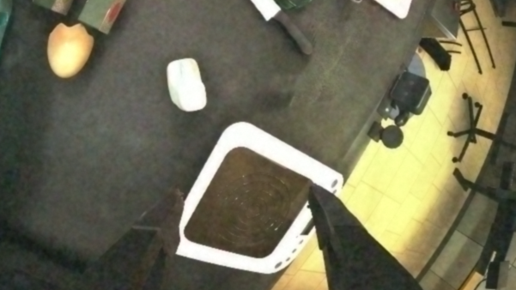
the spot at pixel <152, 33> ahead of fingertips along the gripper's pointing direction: 14.6 cm
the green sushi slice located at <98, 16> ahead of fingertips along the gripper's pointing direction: 10.9 cm
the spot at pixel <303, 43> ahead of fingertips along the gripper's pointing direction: 17.7 cm
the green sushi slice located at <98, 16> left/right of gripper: left
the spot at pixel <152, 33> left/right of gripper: left
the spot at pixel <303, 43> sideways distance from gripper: 5.3 cm right
